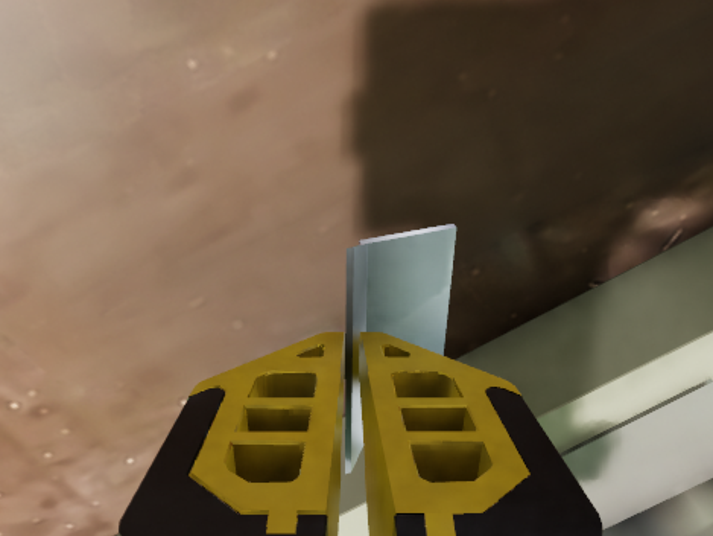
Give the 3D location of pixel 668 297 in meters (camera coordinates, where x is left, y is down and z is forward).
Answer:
(-0.100, 0.008, 0.223)

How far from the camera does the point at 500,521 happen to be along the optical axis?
0.09 meters

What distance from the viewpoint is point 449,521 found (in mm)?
88

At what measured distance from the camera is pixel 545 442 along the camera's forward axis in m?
0.10

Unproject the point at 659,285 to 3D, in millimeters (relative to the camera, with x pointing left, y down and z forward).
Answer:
(-99, 4, 228)

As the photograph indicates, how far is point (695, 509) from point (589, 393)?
6.4 centimetres

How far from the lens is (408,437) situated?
0.11 metres

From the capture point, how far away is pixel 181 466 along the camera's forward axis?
3.85 inches

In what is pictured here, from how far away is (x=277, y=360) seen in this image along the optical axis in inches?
5.17

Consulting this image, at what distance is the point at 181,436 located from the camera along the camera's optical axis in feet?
0.35

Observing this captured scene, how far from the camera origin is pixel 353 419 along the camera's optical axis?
156mm

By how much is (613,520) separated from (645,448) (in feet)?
0.11

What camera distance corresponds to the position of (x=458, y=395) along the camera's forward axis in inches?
4.75

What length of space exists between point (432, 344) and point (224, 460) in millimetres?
79

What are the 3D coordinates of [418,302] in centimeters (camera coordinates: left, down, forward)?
(-1.4, 0.7, 15.8)
